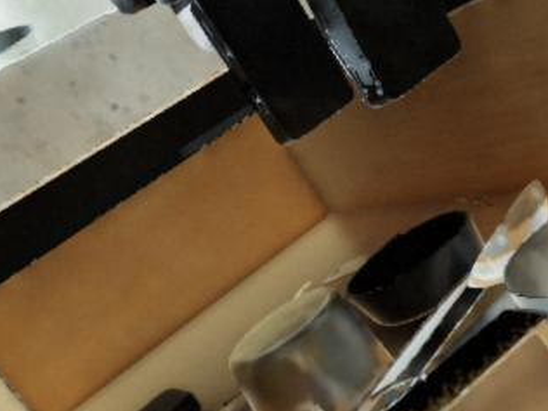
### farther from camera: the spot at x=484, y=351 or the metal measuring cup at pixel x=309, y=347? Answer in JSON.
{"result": "metal measuring cup at pixel x=309, y=347"}

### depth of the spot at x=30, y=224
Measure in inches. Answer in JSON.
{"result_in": 11}

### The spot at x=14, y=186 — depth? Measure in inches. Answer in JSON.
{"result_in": 10}

